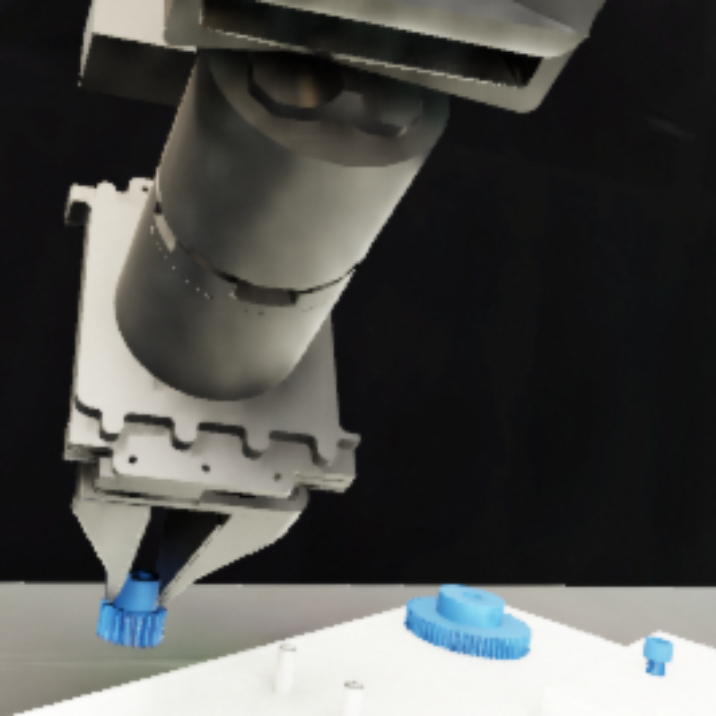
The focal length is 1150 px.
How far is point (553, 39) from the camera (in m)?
0.211
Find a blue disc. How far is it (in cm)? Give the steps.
Position in the image: (453, 628)
Edges: (406, 611), (532, 632)
Size in the image = sqrt((532 - 406)**2 + (632 - 611)**2) = 128 px
Real size ~ 6.3 cm
Distance from the camera = focal length * real size / size in the image = 1150 * 6.3 / 128 = 56.6 cm
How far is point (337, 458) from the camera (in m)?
0.320
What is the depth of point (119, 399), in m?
0.307
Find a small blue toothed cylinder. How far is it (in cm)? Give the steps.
Position in the image: (117, 620)
Edges: (128, 645), (139, 567)
Size in the image = sqrt((139 - 128)**2 + (645 - 567)**2) = 79 px
Real size ~ 2.5 cm
Distance from the camera = focal length * real size / size in the image = 1150 * 2.5 / 79 = 36.4 cm
